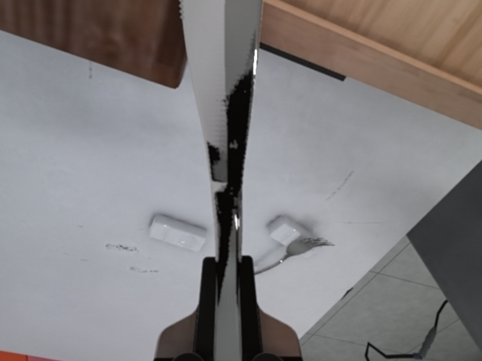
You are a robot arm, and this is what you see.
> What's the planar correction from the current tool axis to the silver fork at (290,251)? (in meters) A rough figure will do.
0.08 meters to the right; 0.19 meters down
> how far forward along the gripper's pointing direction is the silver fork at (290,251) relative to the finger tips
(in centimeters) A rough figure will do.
17 centimeters
